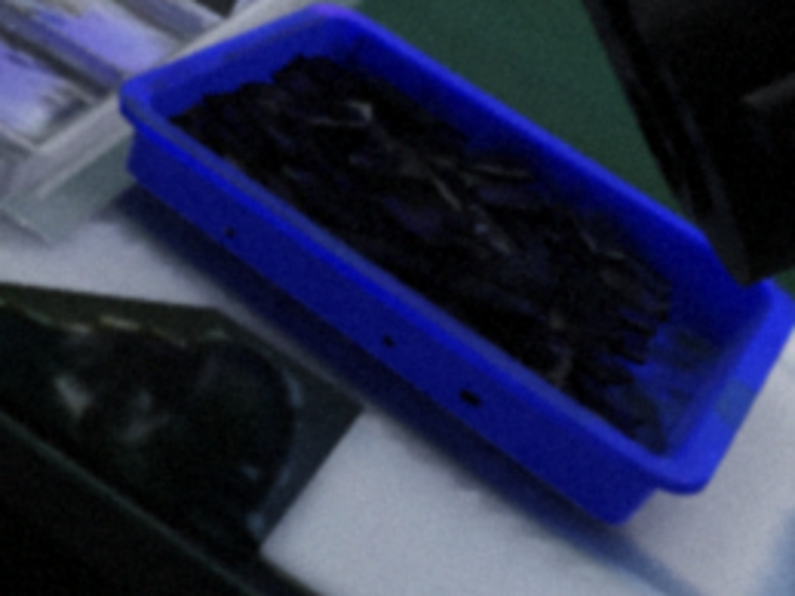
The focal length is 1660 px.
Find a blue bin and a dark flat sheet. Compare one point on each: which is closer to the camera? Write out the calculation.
Blue bin: at (428, 281), depth ≈ 53.7 cm
Dark flat sheet: at (93, 373), depth ≈ 45.5 cm
Comparison: 45.5 < 53.7
Closer: dark flat sheet
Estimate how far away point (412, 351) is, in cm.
51.5
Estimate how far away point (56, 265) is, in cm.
49.5
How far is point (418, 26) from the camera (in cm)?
80.0
